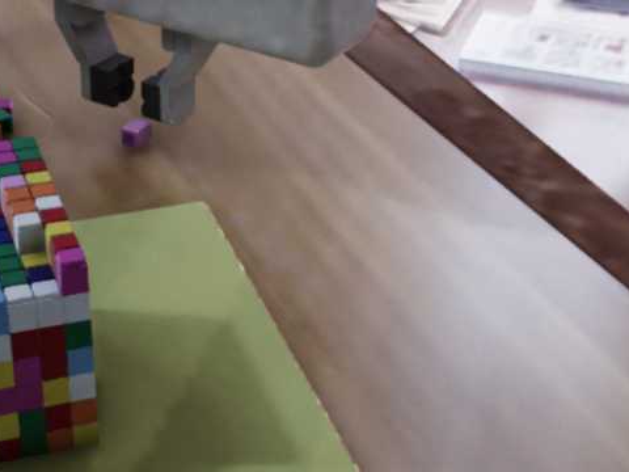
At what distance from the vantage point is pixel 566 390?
0.55m

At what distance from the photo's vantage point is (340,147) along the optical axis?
2.255 ft

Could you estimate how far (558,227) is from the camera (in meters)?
0.66

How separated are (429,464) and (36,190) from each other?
0.489 feet

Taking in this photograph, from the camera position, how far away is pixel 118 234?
617 millimetres

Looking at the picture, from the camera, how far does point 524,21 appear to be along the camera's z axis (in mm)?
1917

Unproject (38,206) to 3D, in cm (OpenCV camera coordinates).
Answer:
(-8.4, -0.9, 50.1)

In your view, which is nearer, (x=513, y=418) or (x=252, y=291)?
(x=513, y=418)

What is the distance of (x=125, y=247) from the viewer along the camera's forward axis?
0.61 metres

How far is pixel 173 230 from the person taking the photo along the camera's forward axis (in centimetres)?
62.0

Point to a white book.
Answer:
(621, 68)

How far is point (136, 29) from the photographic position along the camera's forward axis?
785 millimetres

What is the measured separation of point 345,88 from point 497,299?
0.18 meters

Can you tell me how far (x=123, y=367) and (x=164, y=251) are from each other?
7.4 cm

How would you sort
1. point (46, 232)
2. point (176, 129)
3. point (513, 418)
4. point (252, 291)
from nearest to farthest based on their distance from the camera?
point (46, 232), point (513, 418), point (252, 291), point (176, 129)

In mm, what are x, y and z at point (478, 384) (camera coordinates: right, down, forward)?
(55, 50, 547)

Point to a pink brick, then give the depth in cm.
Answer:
[136,131], 67.8 cm

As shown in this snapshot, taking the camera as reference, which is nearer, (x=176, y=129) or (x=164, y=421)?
(x=164, y=421)
